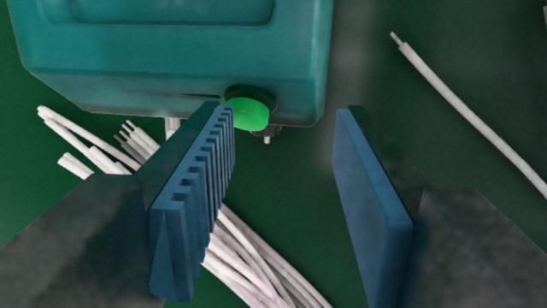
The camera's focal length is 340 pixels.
* **left-right and up-down from the tool axis to the spot at x=358, y=41:** Right: 3.3 cm and up: 1.5 cm
* **sideways offset of the spot at x=3, y=34 from fingertips:** Left: 16.0 cm
* **the spot at x=358, y=41 observed depth:** 15.2 cm
* **Wrist image vertical direction from the tool axis for the spot at x=284, y=43:** Up
* **tool-frame up/down offset to the spot at x=3, y=34:** Up: 1.4 cm
